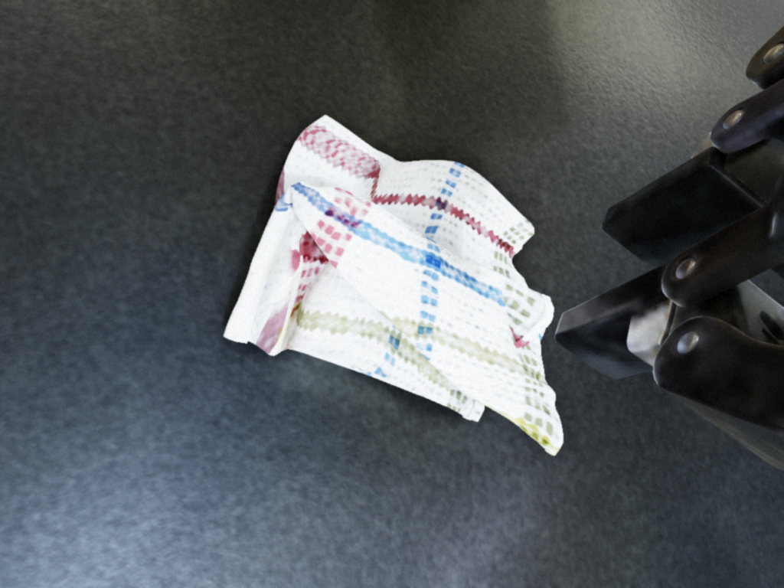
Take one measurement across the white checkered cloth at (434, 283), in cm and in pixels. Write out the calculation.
True size ≈ 12.1 cm
Edge pixels: (267, 224), (548, 324)
Size in pixels = √((548 - 267)² + (324 - 224)²) = 298 px
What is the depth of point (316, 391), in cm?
24.6
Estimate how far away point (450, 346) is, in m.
0.226
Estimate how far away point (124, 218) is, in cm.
23.8
